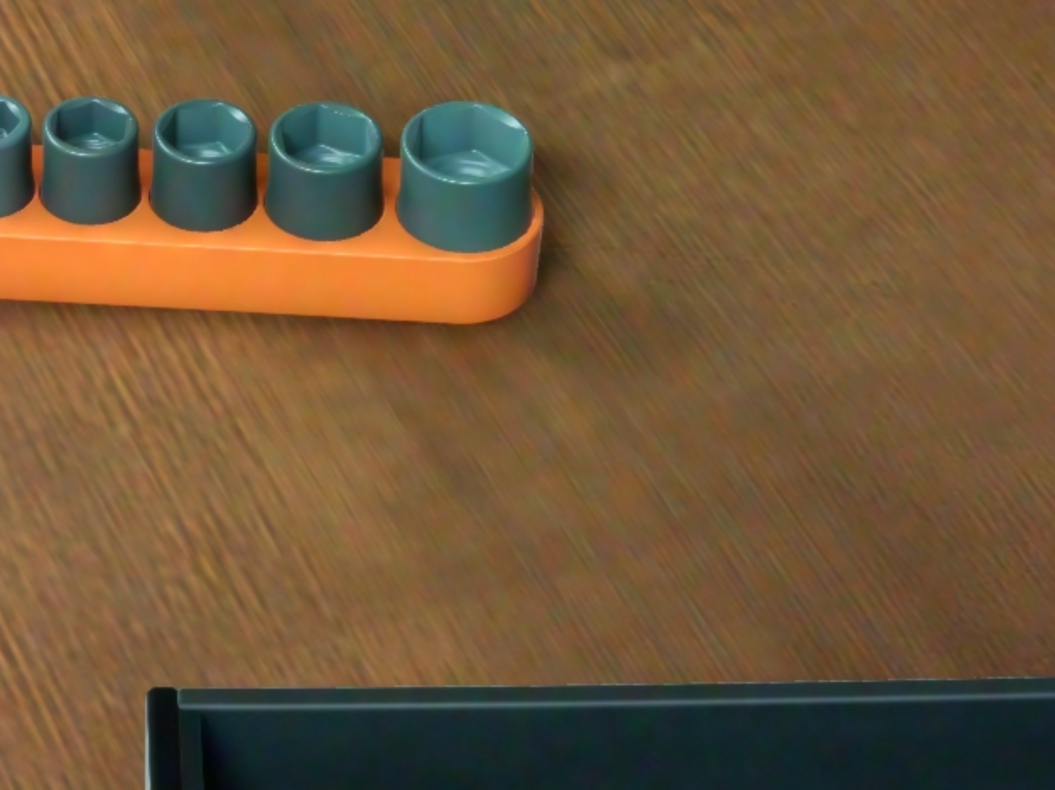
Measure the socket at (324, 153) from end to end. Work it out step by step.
True size: about 1.7 cm
Edge pixels: (324, 101), (324, 241)
Size in the image = 241 - 101 = 140 px
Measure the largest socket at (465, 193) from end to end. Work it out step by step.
True size: about 1.9 cm
Edge pixels: (465, 101), (465, 252)
Size in the image = 252 - 101 = 151 px
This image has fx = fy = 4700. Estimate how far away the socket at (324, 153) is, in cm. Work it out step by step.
Depth = focal length * true size / size in the image = 4700 * 1.7 / 140 = 57.1 cm
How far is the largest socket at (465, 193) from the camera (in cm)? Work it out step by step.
Depth = focal length * true size / size in the image = 4700 * 1.9 / 151 = 59.1 cm
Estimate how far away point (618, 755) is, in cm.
39.9
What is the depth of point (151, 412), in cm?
54.1
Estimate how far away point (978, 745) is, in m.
0.40
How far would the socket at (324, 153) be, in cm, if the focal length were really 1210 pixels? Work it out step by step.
Depth = focal length * true size / size in the image = 1210 * 1.7 / 140 = 14.7 cm
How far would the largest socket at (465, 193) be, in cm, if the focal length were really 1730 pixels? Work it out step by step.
Depth = focal length * true size / size in the image = 1730 * 1.9 / 151 = 21.8 cm
